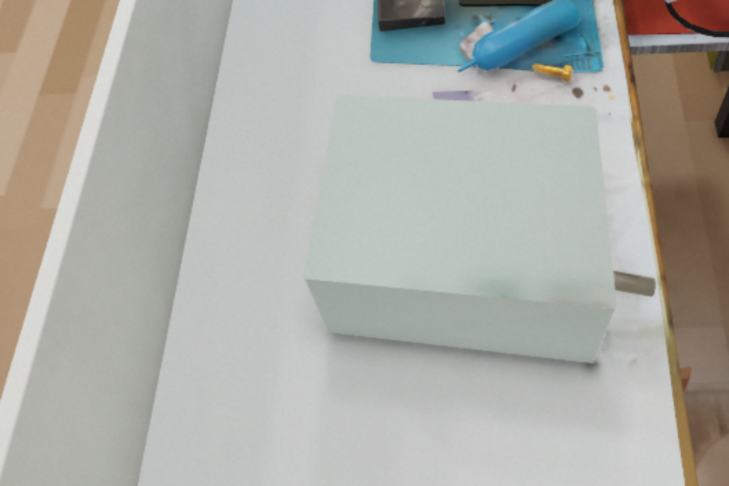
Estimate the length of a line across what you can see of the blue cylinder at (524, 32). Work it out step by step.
Physical size ≈ 16.0 cm
Edges: (458, 69), (575, 5)
Size in pixels = √((575 - 458)² + (69 - 5)²) = 133 px
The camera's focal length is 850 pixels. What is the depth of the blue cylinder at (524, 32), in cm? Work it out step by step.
Depth = focal length · physical size / size in pixels = 850 · 16.0 / 133 = 102.3 cm
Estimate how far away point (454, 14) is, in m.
1.053
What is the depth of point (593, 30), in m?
1.016
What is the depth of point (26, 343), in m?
0.596
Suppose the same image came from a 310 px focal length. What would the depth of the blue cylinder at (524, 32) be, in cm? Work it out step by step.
Depth = focal length · physical size / size in pixels = 310 · 16.0 / 133 = 37.3 cm
